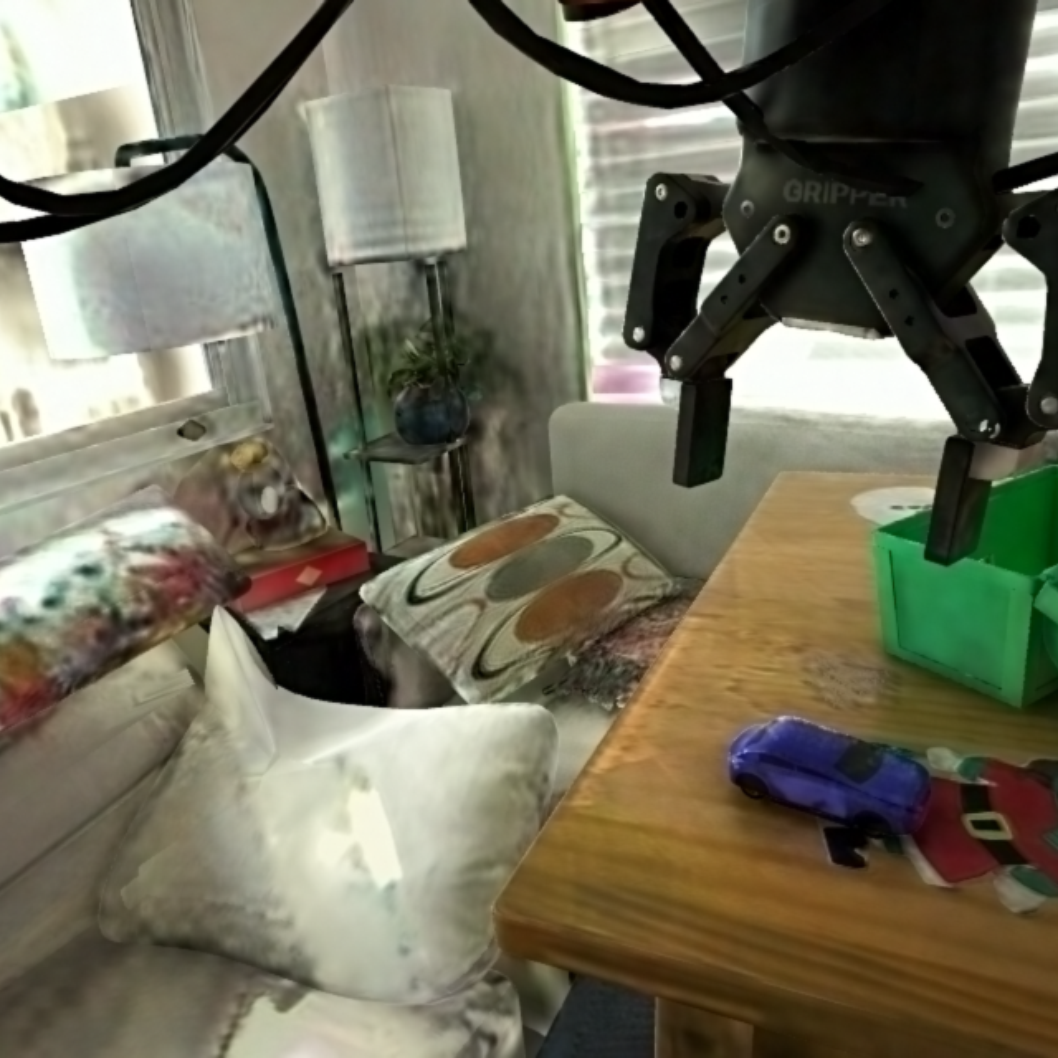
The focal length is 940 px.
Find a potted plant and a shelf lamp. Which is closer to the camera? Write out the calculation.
Potted plant: at (415, 420), depth: about 205.8 cm
Shelf lamp: at (376, 152), depth: about 182.0 cm
Depths: 182.0 < 205.8
Closer to the camera: shelf lamp
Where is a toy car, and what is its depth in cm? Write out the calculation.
Location: (843, 777)
Edges: (732, 744), (928, 808)
Apparent span = sqrt((928 - 732)^2 + (808 - 744)^2) = 206 px
Physical span: about 6.9 cm
Distance = focal length * physical span / apparent span = 940 * 6.9 / 206 = 31.5 cm
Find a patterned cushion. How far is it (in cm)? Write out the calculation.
Location: (501, 582)
Edges: (479, 526), (562, 659)
Apparent span = sqrt((562 - 479)^2 + (659 - 526)^2) = 157 px
Physical span: about 26.6 cm
Distance = focal length * physical span / apparent span = 940 * 26.6 / 157 = 159.3 cm
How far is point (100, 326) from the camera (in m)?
1.34
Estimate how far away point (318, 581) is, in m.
1.68
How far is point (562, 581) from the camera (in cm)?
150.2
